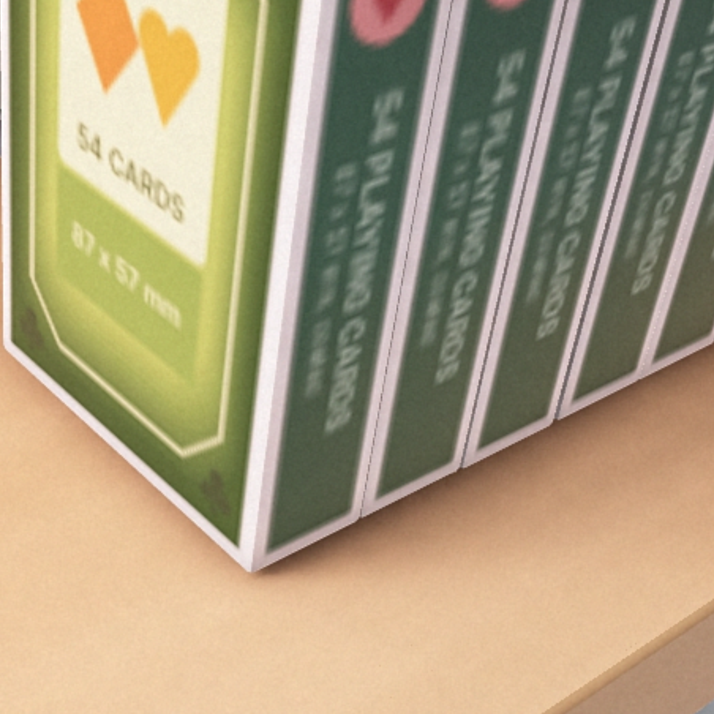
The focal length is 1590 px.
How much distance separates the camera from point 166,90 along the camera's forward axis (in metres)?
0.178

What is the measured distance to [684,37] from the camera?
20.2 centimetres

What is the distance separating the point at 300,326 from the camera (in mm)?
179

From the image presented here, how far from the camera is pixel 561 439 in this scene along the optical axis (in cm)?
23.1

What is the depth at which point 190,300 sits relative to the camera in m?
0.188

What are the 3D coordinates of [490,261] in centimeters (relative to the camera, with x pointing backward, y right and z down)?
(-19.9, 1.6, -1.2)

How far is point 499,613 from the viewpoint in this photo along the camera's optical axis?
200mm

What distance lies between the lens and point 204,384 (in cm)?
19.2

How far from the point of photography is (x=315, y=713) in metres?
0.182

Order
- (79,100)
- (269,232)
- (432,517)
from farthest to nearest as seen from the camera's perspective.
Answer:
(432,517) → (79,100) → (269,232)

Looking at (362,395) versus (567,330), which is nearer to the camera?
(362,395)

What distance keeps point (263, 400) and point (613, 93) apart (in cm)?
5.8

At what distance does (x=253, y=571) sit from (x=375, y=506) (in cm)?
2.1

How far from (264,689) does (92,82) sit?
7.5 centimetres

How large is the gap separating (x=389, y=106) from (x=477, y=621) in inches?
2.64

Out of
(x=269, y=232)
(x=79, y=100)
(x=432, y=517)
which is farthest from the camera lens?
(x=432, y=517)

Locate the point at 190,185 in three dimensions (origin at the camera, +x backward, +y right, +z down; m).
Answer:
(-0.181, -0.019, -0.019)

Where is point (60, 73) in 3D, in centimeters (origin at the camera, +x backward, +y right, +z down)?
(-19.4, -3.6, -3.5)

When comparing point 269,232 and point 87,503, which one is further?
point 87,503

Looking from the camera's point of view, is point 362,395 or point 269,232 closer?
point 269,232

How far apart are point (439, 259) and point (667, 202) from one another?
4.6cm

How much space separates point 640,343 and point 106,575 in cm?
8.9

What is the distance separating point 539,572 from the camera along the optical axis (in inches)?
8.17
